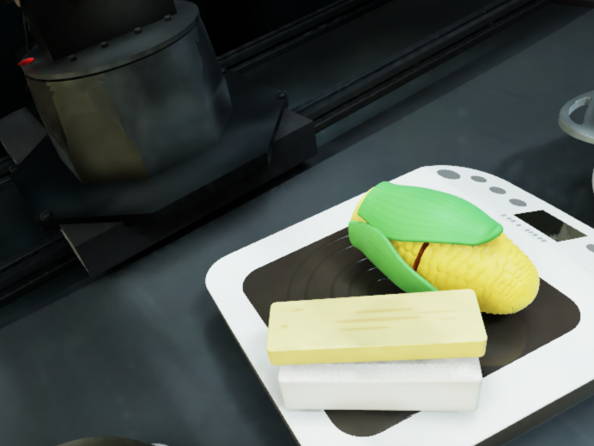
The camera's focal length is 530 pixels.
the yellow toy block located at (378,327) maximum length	0.075 m
